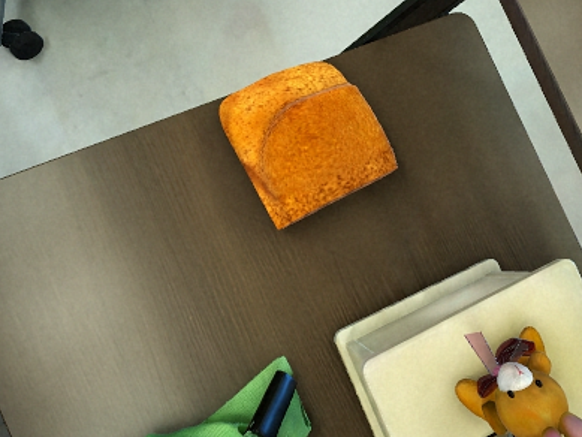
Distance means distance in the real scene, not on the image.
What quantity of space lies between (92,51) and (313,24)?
0.464m

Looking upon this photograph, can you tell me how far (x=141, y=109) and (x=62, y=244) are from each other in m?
0.768

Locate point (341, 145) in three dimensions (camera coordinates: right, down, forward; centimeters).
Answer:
(3.6, -5.1, 35.6)

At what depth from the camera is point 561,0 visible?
11.84 inches

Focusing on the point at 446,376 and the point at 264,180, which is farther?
the point at 264,180

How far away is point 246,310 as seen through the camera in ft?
1.296

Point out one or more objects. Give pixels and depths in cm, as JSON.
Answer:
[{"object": "orange slab", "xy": [285, 115], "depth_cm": 36.0}, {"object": "plush toy", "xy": [543, 421], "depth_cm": 23.7}]

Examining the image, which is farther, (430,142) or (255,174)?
(430,142)

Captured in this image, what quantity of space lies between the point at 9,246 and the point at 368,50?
12.02 inches

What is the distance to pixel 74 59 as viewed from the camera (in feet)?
3.632

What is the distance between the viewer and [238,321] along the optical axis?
1.292ft

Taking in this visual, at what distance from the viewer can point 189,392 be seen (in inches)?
15.22

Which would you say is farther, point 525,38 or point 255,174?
point 255,174

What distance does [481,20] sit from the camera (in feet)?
3.895

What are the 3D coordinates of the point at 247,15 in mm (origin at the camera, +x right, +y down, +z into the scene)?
(-91, -446, 1144)

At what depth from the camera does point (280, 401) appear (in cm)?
37.2

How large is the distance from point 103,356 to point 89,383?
0.065ft

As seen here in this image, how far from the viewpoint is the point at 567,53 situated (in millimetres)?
297
